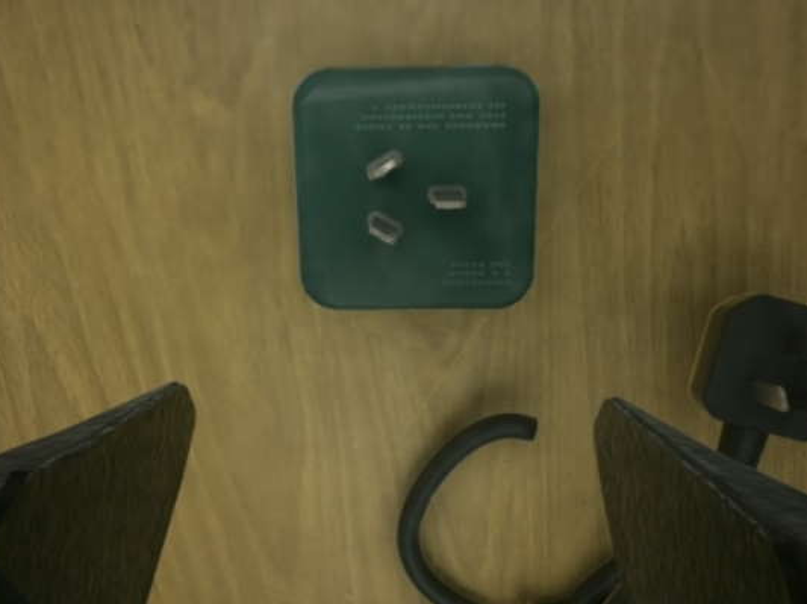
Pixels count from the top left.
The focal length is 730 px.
[request] distance from fingertips to the dark green travel adapter?
[reply] about 3.7 cm
[request] Which of these is nearer to the robot's fingertips: the spot at (x=718, y=174) or the spot at (x=374, y=127)?
[reply] the spot at (x=374, y=127)
[request] Is the spot at (x=144, y=191) still farther away than 5.2 cm along the line the tool tip is pointing?
[reply] yes
[request] With respect to the gripper, is the spot at (x=144, y=191) located on the left or on the right?
[reply] left
